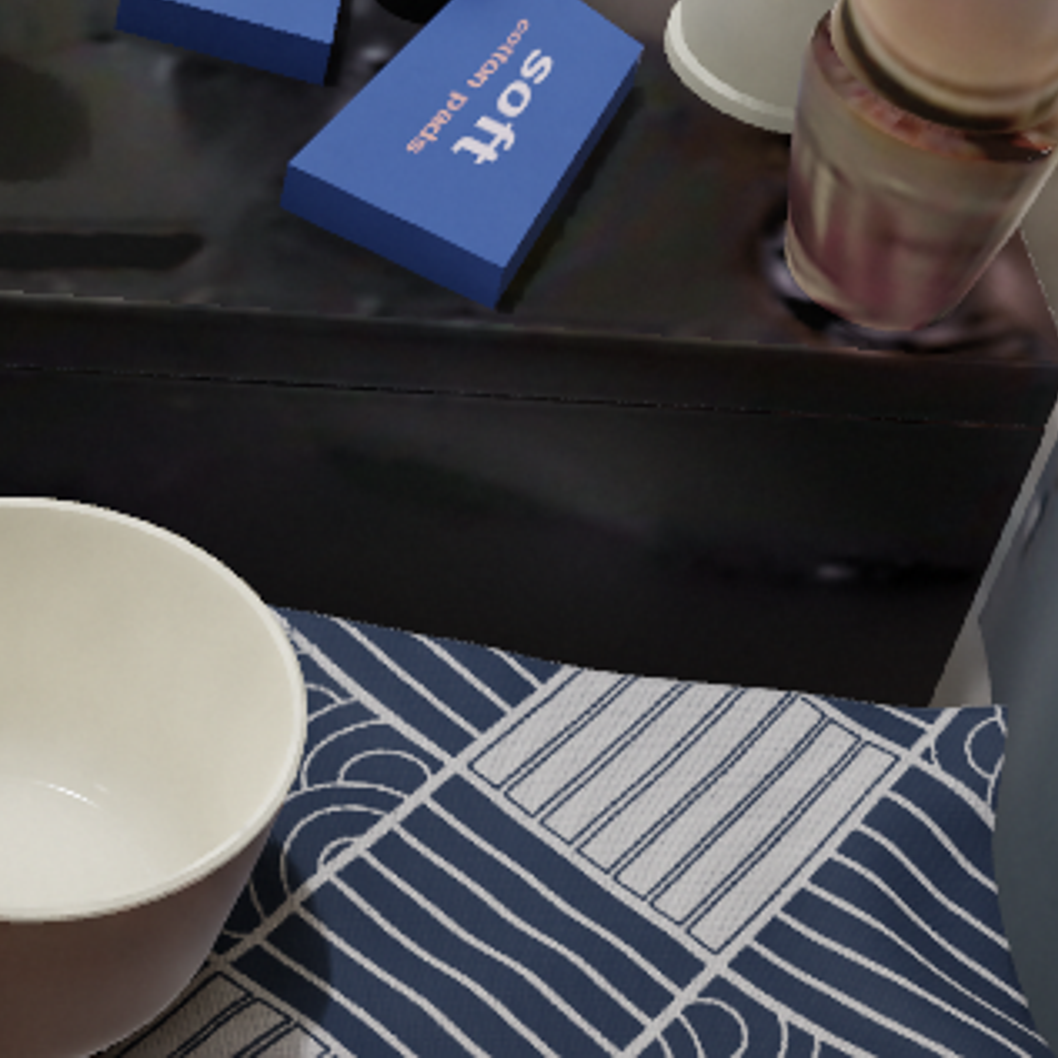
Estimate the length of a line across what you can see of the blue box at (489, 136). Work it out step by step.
Physical size ≈ 5.2 cm
Endpoints: (383, 70), (570, 186)
Apparent size = √((570 - 383)² + (186 - 70)²) = 220 px
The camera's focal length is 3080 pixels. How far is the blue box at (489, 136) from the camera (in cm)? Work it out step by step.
Distance = focal length · physical size / apparent size = 3080 · 5.2 / 220 = 72.8 cm
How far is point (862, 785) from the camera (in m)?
0.712
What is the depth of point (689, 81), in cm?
78.5
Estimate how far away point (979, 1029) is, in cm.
65.9
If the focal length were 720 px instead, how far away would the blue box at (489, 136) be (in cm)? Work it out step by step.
Distance = focal length · physical size / apparent size = 720 · 5.2 / 220 = 17.0 cm
